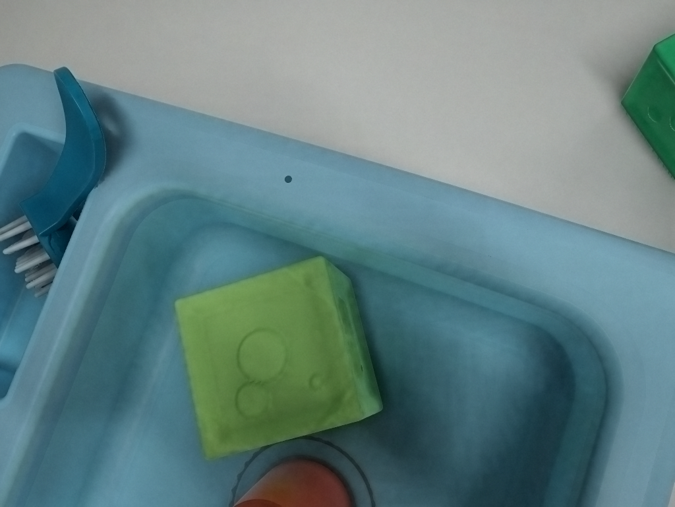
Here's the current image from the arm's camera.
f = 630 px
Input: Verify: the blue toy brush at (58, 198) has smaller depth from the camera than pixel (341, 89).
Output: Yes
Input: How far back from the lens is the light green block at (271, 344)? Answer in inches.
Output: 8.1 inches
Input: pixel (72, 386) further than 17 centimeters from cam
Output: Yes
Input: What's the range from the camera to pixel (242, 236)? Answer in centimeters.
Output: 26.6 centimeters
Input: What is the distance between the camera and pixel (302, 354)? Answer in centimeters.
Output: 20.4 centimeters
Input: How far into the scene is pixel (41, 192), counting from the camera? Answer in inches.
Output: 9.0 inches
